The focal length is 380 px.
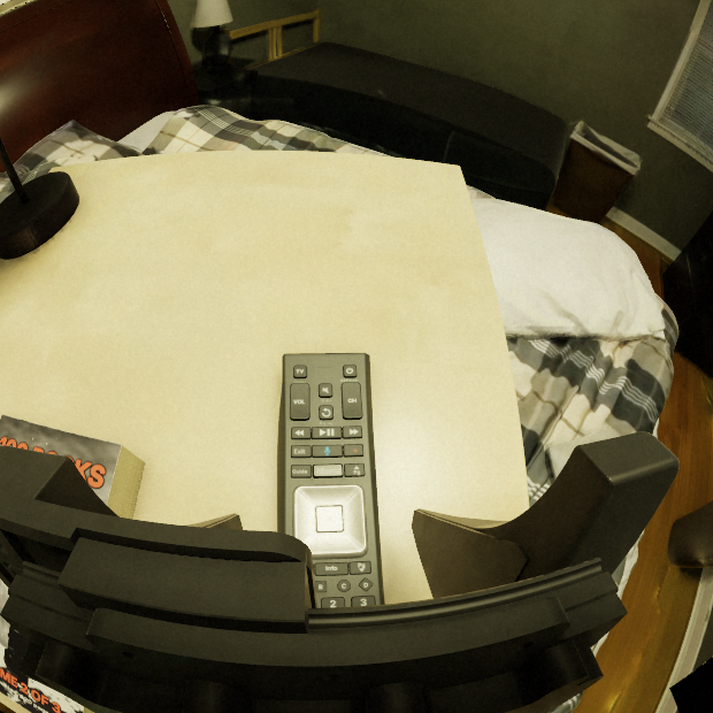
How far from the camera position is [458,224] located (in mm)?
324

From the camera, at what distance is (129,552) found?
0.035m

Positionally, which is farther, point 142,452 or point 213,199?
point 213,199

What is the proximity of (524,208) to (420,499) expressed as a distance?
0.931 meters

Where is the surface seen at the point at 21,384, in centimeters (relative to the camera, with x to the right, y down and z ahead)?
(-25.1, 2.7, 20.9)

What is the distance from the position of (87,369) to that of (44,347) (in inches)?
2.19

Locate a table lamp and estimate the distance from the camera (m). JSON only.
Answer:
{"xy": [28, 208], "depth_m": 0.271}

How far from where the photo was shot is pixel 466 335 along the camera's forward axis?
260 mm

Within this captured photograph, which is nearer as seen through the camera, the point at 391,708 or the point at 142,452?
the point at 391,708

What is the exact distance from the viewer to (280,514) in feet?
0.551

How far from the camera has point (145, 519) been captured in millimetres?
179

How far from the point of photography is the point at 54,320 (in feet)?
0.789

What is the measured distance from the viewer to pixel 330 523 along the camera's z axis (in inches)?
6.54

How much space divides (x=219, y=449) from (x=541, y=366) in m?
0.702

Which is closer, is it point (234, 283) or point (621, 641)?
point (234, 283)

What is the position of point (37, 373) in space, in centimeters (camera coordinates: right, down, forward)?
(-23.7, 1.8, 21.5)

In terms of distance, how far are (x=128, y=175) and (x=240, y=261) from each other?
0.741 ft

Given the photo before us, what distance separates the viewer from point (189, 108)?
1054mm
